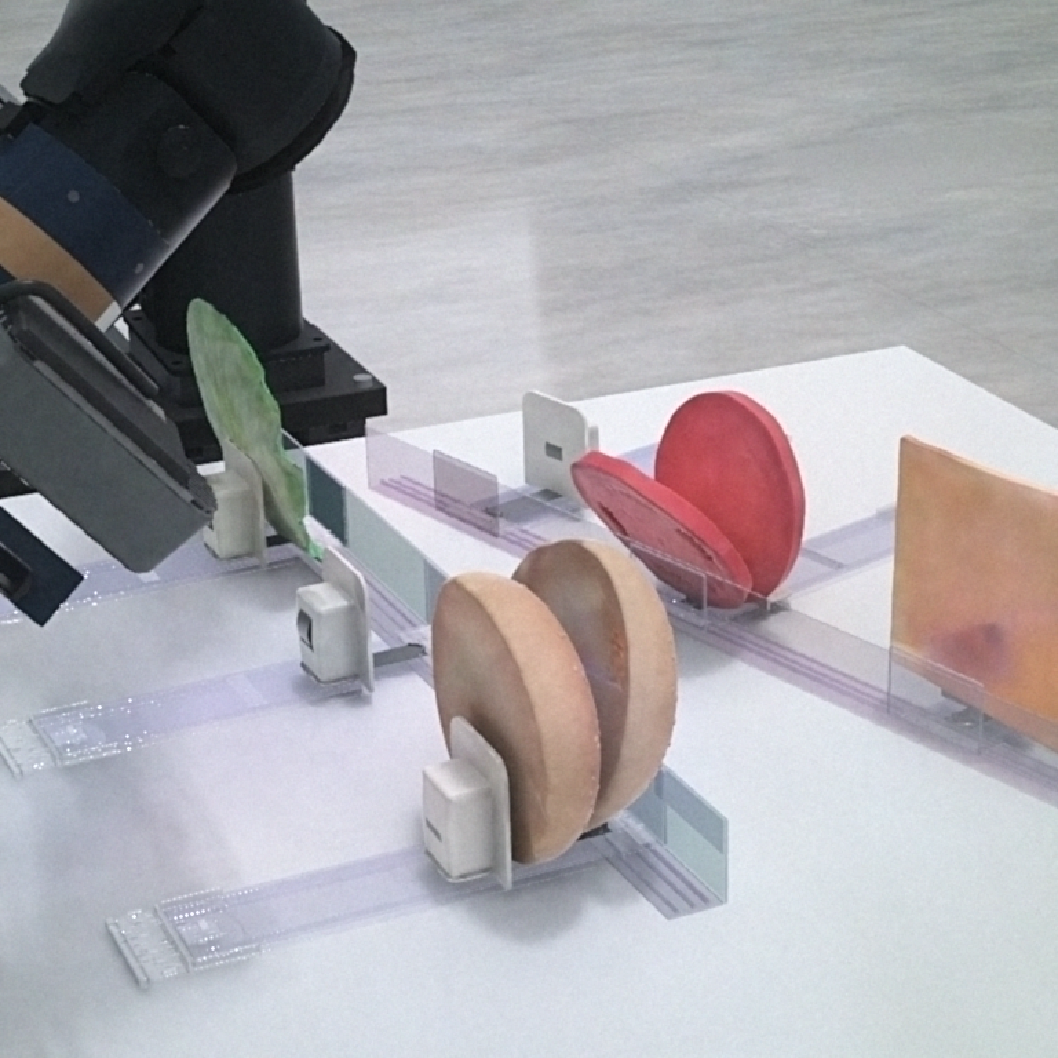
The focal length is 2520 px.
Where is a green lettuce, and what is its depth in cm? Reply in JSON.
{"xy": [239, 396], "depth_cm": 100.6}
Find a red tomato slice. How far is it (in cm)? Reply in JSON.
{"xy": [608, 478], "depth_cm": 93.7}
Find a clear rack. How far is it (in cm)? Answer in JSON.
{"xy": [460, 502], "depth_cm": 105.9}
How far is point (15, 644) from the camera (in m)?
0.976
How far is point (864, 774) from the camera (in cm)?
86.0
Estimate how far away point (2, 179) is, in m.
0.670
